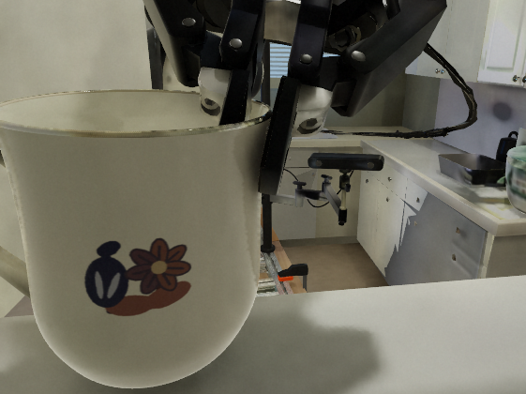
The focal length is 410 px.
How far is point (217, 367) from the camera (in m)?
0.17
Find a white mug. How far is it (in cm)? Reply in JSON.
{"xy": [122, 182], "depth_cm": 10.8}
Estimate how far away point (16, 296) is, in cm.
24.3
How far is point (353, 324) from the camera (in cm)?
20.6
